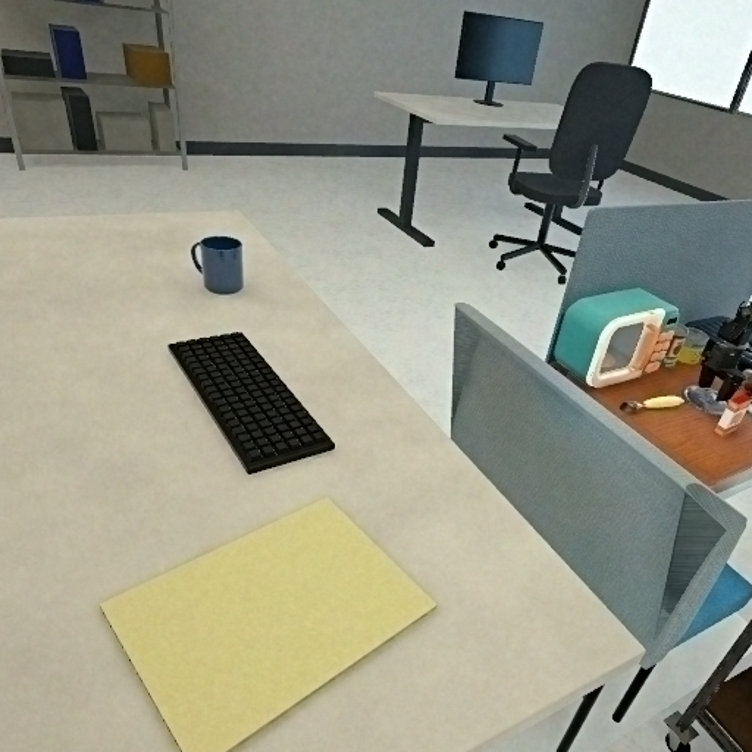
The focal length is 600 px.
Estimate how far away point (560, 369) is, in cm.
122.6
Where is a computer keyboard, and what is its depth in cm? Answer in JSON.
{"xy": [219, 381], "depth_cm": 94.1}
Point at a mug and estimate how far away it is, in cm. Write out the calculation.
Pixel: (226, 257)
Endpoints: (217, 236), (217, 293)
Size in the image = 293 − 236 = 57 px
Real size ≈ 11.9 cm
Distance = focal length × real size / size in the image = 600 × 11.9 / 57 = 125.3 cm
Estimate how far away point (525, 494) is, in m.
1.169
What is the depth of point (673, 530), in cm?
87.4
